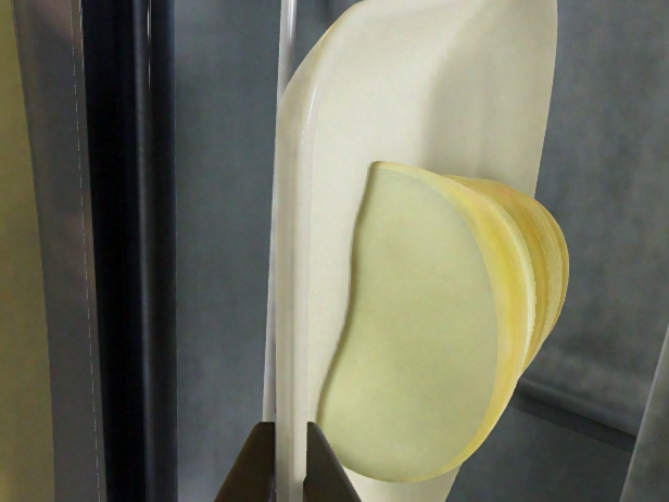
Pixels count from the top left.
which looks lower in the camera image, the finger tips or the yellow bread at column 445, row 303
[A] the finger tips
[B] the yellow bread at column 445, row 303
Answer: [A] the finger tips
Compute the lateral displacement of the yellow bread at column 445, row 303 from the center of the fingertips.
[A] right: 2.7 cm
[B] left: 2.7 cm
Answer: [A] right: 2.7 cm
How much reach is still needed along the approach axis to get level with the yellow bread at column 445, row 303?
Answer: 0.9 cm.
